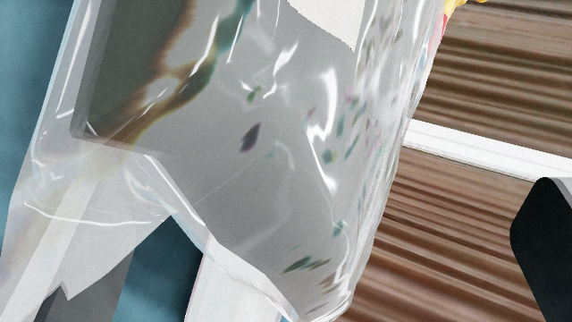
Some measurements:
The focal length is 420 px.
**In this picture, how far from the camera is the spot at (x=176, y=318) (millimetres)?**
144 mm.

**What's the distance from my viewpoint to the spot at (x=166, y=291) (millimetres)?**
133 mm.

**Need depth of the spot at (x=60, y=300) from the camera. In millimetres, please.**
64 mm.

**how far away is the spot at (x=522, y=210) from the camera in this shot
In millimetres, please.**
91 mm.

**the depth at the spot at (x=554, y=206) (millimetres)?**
80 mm.

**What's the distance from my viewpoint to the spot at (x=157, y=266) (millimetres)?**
125 mm.

